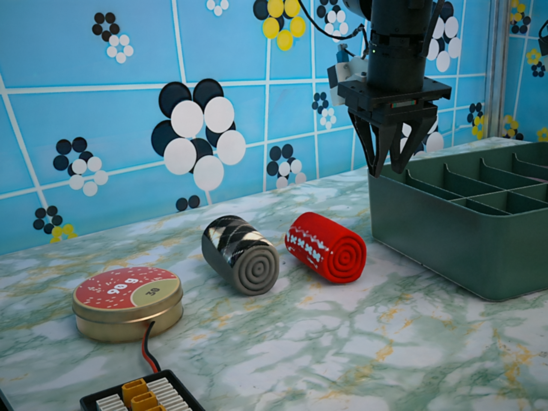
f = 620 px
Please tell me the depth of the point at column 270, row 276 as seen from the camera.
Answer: 61.9 cm.
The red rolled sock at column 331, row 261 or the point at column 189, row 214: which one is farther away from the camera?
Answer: The point at column 189, row 214.
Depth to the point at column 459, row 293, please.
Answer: 61.1 cm.
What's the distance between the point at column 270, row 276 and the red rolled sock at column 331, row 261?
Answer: 6.3 cm.
